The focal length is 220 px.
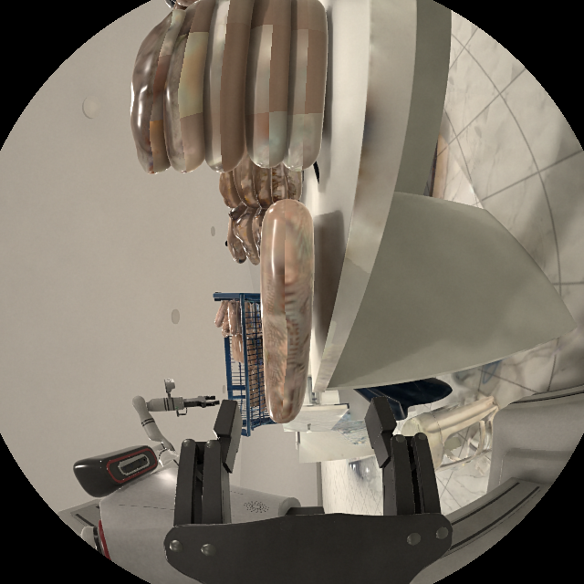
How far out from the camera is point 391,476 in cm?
5.8

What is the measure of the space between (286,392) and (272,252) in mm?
78

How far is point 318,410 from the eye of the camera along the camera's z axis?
0.623 metres

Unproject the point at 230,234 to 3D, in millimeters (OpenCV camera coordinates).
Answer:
(-130, -120, 449)

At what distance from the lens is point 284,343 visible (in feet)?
0.364

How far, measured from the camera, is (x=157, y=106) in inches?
3.41

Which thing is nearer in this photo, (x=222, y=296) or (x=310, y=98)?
(x=310, y=98)

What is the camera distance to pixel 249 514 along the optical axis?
20.8cm

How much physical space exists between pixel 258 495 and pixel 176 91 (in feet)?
1.693

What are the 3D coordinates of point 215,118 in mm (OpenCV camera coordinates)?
(-46, -105, 101)

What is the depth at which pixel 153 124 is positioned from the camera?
9.5cm

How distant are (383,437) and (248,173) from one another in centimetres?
39.7

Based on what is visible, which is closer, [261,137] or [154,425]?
[261,137]

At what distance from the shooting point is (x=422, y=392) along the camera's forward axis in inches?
28.16

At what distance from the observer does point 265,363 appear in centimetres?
12.4

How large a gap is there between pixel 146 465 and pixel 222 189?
0.547m

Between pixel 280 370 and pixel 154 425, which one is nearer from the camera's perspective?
pixel 280 370
